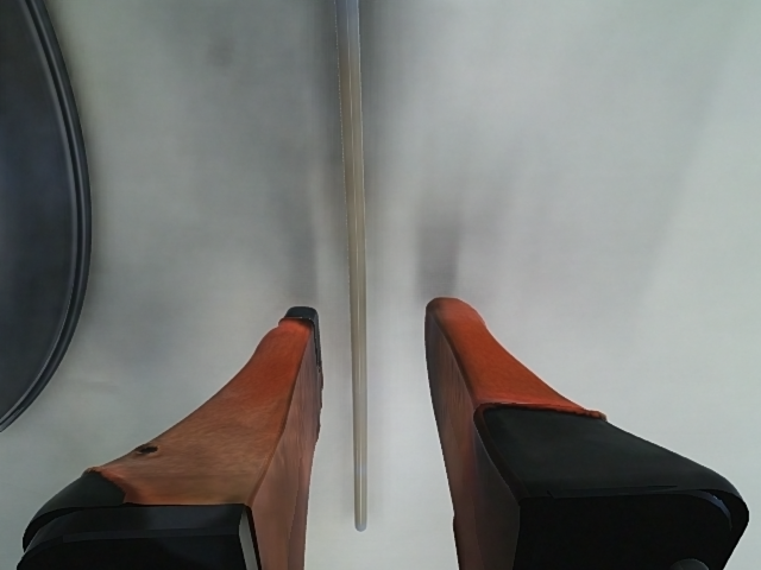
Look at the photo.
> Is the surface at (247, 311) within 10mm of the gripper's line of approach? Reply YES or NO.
NO
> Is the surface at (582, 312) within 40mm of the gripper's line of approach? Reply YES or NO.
NO
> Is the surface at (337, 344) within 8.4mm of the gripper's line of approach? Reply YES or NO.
NO
